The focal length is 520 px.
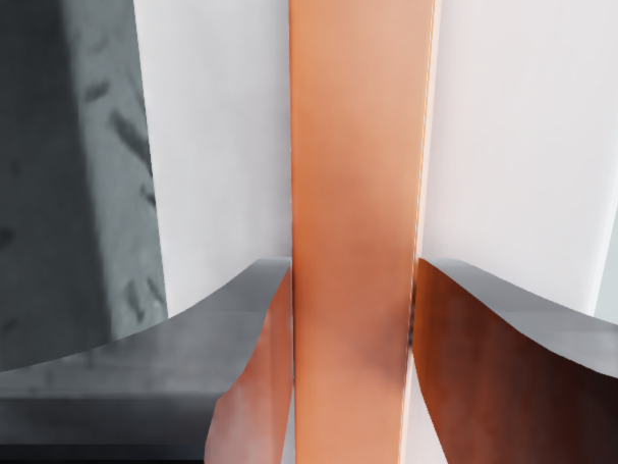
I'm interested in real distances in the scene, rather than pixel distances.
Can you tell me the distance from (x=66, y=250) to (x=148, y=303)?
7.5 cm

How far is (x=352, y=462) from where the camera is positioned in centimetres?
10.1

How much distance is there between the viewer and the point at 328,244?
86mm

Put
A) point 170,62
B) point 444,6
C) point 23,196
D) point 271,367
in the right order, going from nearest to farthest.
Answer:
point 271,367
point 444,6
point 170,62
point 23,196

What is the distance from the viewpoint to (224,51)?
109 millimetres

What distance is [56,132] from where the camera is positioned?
228mm

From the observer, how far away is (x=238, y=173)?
118 mm

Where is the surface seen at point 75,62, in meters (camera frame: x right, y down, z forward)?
(-0.104, -0.076, 0.234)

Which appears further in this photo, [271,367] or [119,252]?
[119,252]

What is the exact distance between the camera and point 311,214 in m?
0.084

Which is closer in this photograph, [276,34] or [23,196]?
[276,34]

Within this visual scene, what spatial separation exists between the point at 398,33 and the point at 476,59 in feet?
0.088

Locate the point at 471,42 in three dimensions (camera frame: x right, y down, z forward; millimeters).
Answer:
(29, -34, 93)

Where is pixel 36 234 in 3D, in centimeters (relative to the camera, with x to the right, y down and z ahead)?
(-11.7, 0.1, 22.4)

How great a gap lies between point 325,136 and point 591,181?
0.166 ft

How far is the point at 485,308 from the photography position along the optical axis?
2.62 inches

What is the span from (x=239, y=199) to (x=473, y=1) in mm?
62

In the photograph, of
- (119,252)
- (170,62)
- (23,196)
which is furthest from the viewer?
(119,252)

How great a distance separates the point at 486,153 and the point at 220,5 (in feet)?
0.199

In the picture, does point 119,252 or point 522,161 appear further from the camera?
point 119,252

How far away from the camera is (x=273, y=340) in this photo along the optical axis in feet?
0.232

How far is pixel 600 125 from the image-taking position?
90 millimetres

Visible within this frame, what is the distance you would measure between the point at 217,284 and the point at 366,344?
51 mm
